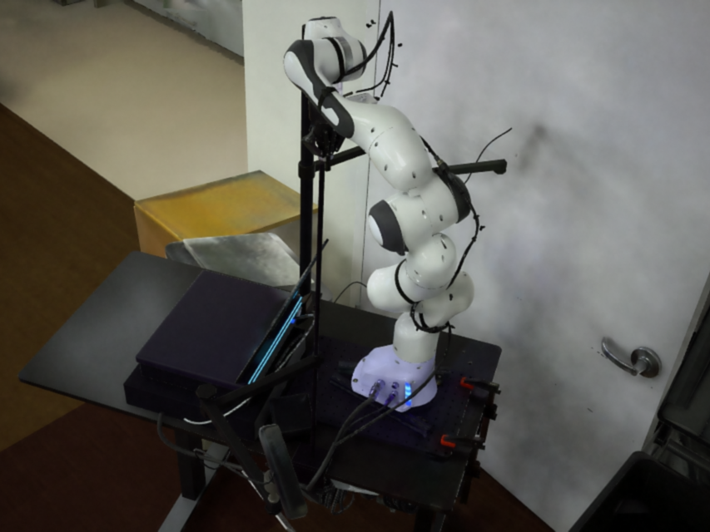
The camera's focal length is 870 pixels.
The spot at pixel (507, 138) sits 2.4 metres from the camera.
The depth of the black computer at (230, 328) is 2.3 metres.
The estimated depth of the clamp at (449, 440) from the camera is 2.2 metres.
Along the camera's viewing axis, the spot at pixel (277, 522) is 2.9 metres out.
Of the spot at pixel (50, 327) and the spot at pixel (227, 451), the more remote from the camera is the spot at pixel (50, 327).
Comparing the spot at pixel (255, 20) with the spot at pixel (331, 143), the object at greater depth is the spot at pixel (255, 20).
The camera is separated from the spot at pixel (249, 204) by 3.3 metres.
